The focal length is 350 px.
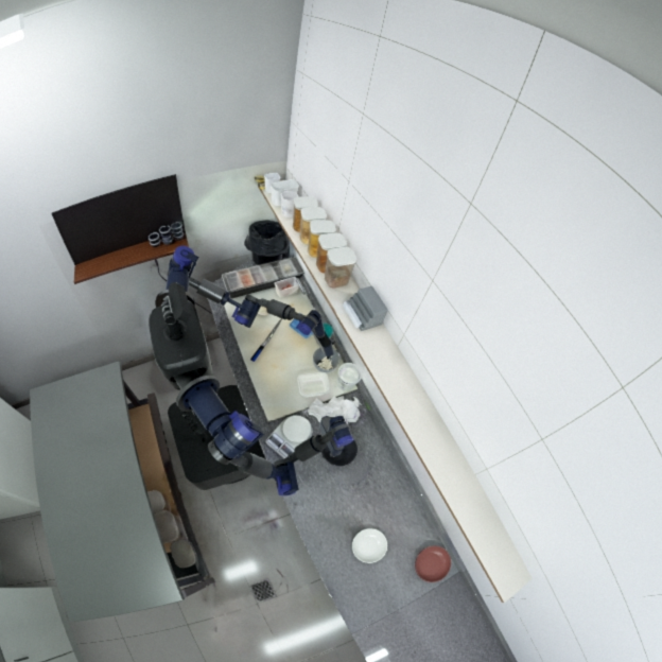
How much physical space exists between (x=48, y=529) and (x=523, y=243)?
2.239 metres

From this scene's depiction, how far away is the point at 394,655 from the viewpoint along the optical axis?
3.559ft

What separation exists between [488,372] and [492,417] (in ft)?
0.492

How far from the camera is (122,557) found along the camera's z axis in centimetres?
118.4

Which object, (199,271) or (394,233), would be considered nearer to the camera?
(394,233)

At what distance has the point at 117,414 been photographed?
157.9 centimetres

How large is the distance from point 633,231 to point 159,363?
1.363 m

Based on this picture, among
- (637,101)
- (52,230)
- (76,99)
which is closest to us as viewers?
(637,101)

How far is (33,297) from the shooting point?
65.03 inches

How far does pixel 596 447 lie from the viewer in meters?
0.651

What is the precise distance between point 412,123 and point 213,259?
5.564 ft

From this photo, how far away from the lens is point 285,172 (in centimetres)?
198.2

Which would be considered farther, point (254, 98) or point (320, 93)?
point (254, 98)

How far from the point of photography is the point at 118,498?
4.403 ft

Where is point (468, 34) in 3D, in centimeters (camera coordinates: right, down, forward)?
(34.2, -73.8, 61.2)

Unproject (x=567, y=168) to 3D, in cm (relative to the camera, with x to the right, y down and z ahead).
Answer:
(48.7, -33.6, 56.0)

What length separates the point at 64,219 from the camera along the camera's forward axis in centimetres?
143.2

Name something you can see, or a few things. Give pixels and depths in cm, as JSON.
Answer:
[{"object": "empty rectangular container", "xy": [317, 386], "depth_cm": 181.7}, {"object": "red bowl", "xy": [430, 557], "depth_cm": 137.9}, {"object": "crumpled white sheet", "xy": [337, 406], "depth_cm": 170.6}]
